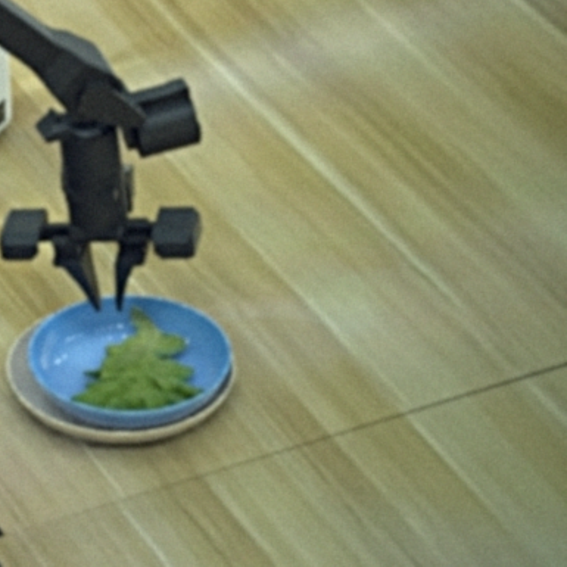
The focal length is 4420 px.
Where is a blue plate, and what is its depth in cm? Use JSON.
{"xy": [83, 337], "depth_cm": 426.9}
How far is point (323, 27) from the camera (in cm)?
476.6
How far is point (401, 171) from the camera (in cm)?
452.8
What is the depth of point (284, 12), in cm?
479.2
